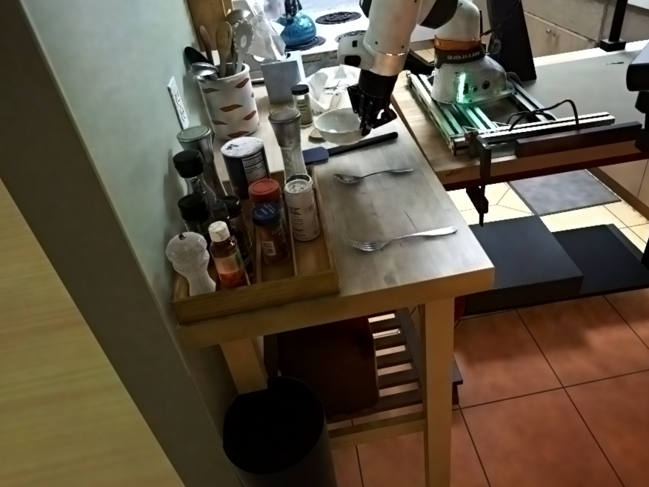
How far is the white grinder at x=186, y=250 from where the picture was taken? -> 70.8 cm
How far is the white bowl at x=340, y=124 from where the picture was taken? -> 111.9 cm
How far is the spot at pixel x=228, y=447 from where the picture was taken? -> 94.9 cm
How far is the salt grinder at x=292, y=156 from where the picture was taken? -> 94.2 cm
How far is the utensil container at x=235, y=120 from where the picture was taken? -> 127.7 cm
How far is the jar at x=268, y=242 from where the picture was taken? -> 81.5 cm
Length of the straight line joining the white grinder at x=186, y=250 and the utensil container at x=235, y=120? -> 67.0 cm
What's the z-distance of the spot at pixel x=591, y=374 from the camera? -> 161.9 cm
